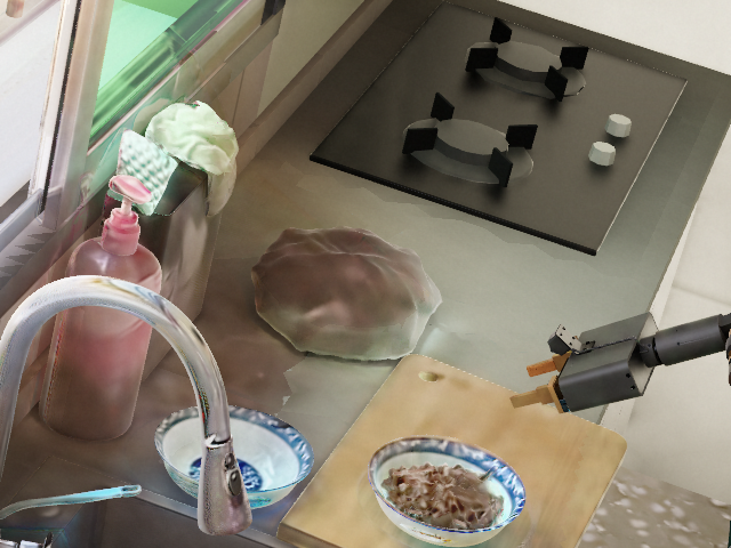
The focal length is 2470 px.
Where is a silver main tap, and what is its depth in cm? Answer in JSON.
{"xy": [218, 520], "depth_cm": 229.9}
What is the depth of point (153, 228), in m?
2.773
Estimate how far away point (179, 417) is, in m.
2.757
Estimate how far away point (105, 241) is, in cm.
270.0
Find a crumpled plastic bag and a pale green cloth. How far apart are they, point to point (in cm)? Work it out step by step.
Crumpled plastic bag: pixel (319, 308), depth: about 301.9 cm
Pale green cloth: pixel (207, 136), depth: about 290.4 cm
Offset across the image: about 24.2 cm
Depth offset = 301.9 - 290.4 = 11.5 cm
Distance = sqrt(offset across the image^2 + depth offset^2) = sqrt(24.2^2 + 11.5^2) = 26.8 cm
